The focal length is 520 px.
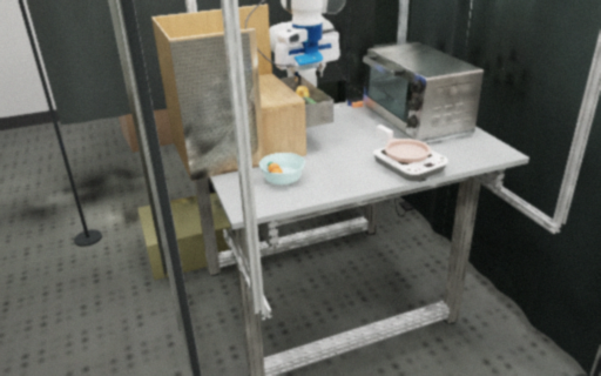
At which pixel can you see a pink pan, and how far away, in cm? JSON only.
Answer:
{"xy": [419, 153], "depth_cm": 151.3}

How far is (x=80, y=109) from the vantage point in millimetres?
2446

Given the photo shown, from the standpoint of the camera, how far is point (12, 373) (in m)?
1.999

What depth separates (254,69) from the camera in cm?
140.6

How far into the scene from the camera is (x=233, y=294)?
235.0cm

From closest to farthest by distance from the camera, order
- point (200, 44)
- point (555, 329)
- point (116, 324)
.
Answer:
point (200, 44) → point (555, 329) → point (116, 324)

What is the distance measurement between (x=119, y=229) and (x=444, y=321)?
68.93 inches

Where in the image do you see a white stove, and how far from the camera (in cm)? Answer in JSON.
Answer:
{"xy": [410, 173], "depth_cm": 141.9}

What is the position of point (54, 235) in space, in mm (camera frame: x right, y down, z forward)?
(-1324, 256, 2806)

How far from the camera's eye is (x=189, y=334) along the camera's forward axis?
3.404 ft

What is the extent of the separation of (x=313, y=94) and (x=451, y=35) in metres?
0.845

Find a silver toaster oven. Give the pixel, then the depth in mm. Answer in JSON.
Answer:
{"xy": [425, 91], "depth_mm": 1550}

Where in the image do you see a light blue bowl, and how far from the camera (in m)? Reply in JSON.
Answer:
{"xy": [288, 165], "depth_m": 1.517}

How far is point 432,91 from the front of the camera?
1.559 m

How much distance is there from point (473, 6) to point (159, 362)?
1.847 metres

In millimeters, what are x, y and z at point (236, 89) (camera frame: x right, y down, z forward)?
(-121, -185, 985)

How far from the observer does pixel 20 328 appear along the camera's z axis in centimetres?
220.6

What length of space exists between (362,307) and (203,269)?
2.581 ft

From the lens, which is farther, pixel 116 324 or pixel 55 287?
pixel 55 287

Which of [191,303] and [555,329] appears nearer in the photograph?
[555,329]

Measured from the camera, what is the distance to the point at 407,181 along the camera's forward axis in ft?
4.744
